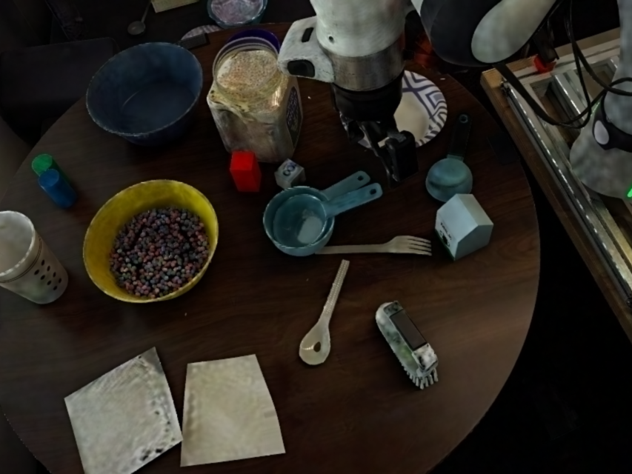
Along the viewing direction, how far away is the white letter cube @ 290,177? I need it in inches.
approx. 34.5in
Determine whether the blue block @ 52,178 or the point at 465,441 is closer to the camera.
the blue block @ 52,178
what is distance of the beige fork @ 400,241 to the camera
I need it in inches.
approx. 32.9in
Please report the distance between the lens and the light blue scoop @ 345,184. I need it in inches.
approx. 33.4in
Which lies at the greater depth: the white paper @ 131,418 or the point at 388,43?
the white paper @ 131,418
Find the depth of the light blue utensil @ 454,178. I need it in inches.
approx. 33.3in
How far would I have to move to get from the light blue scoop @ 345,184 to the blue block @ 52,178 in a straight line? I need it in inches.
approx. 15.9in
distance camera the point at 606,451
I need it in inches.
approx. 67.1in
